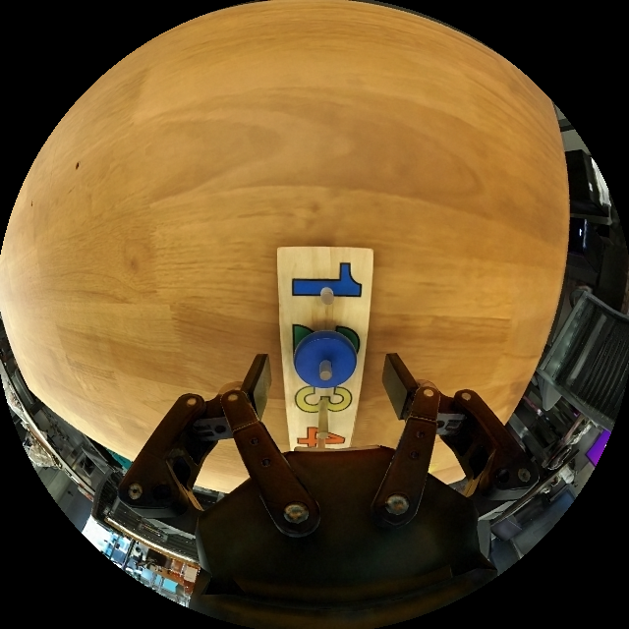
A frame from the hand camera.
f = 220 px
range to the blue ring at x=303, y=363 = 12.7cm
pixel x=332, y=97 z distance from camera = 9.1cm
pixel x=389, y=385 distance from lens = 11.7cm
camera distance difference pixel x=545, y=397 vs pixel x=536, y=274 = 43.6cm
pixel x=439, y=172 camera depth = 10.7cm
closest to lens, pixel x=434, y=456 or pixel x=137, y=189 = Pixel x=137, y=189
